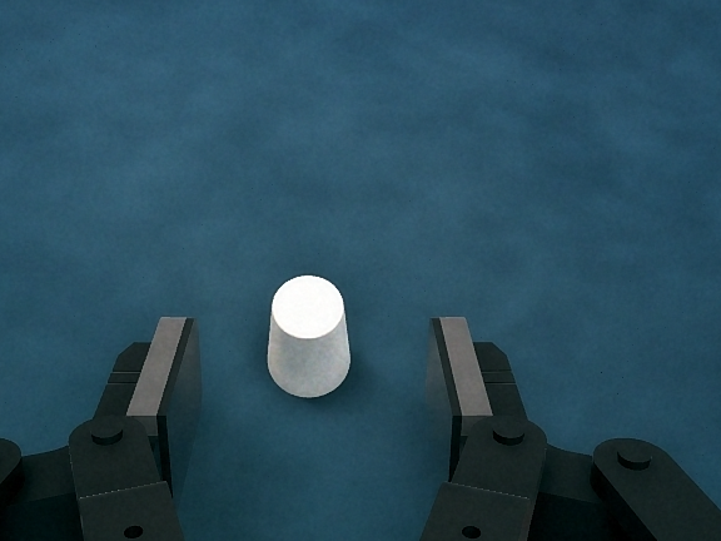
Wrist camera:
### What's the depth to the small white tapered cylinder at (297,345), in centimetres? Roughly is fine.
21 centimetres

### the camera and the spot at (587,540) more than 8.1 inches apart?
No

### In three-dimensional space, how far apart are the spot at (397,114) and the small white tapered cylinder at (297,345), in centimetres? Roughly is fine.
9 centimetres

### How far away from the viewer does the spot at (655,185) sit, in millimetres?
268 millimetres

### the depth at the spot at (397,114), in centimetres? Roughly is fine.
28 centimetres

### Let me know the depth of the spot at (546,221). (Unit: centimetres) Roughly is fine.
26 centimetres

